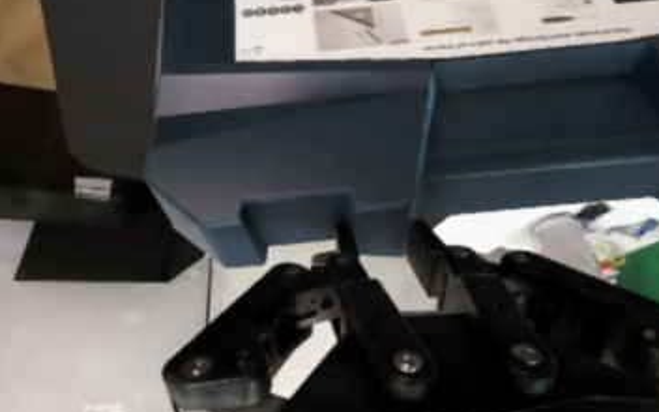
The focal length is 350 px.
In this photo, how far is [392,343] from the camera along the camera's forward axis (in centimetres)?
7.4

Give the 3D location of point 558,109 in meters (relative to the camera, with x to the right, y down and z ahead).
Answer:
(0.109, -0.042, 0.178)

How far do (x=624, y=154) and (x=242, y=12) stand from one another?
0.639 ft

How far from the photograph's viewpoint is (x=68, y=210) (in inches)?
43.78

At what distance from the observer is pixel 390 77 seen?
17.4cm

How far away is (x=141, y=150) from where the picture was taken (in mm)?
537

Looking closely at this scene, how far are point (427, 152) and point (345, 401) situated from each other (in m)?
0.126

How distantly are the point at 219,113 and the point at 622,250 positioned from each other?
4.322ft

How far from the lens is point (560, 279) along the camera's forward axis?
106mm

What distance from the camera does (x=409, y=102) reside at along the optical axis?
16.4 cm

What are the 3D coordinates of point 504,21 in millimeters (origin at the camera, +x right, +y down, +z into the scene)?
(86, -87, 192)

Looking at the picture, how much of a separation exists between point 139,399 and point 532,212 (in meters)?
1.253

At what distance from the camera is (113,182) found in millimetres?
1114

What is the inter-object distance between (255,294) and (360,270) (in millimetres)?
35

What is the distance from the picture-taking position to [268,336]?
0.098m

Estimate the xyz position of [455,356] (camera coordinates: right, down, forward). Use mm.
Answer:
(30, 37, 78)

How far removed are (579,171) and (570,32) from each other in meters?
0.072

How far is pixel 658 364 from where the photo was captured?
7.6 cm
